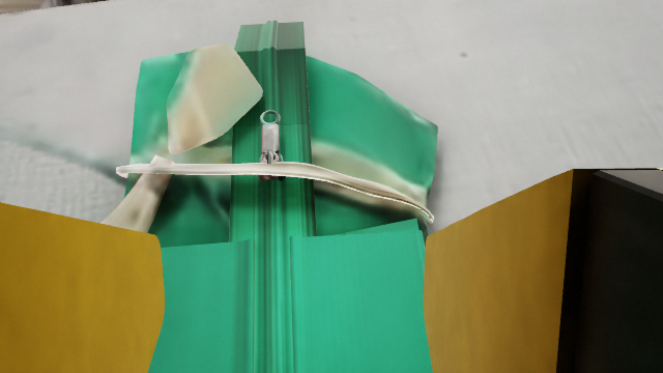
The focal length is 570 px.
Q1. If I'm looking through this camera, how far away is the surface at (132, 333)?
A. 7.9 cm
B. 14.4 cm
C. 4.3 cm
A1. A

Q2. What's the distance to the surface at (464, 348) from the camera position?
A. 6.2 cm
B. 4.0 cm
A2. A

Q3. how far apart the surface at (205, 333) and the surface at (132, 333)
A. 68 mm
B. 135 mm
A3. A

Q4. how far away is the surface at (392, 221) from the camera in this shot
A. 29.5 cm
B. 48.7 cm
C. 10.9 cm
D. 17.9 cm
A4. D

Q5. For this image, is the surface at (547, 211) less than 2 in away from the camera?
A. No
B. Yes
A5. B

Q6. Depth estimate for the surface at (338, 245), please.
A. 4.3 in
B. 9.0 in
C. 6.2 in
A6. C

